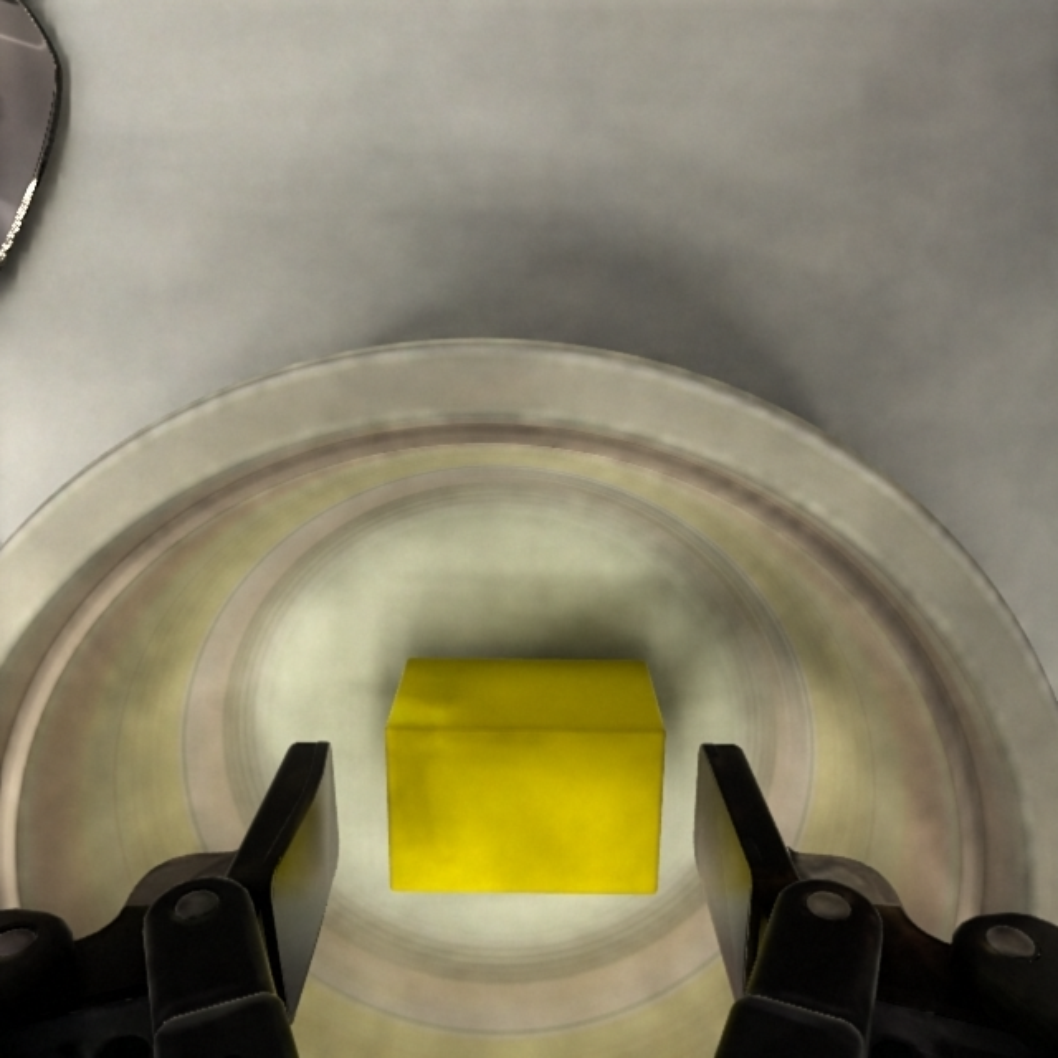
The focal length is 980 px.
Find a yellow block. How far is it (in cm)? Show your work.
Pixel: (523, 777)
Endpoints: (387, 774), (662, 777)
Span in the image = √((662 - 387)² + (777 - 774)²) = 275 px
Physical span ≈ 4.3 cm
Depth = focal length × physical span / span in the image = 980 × 4.3 / 275 = 15.3 cm
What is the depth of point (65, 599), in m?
0.118
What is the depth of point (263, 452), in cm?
11.0
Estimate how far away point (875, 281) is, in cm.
16.3
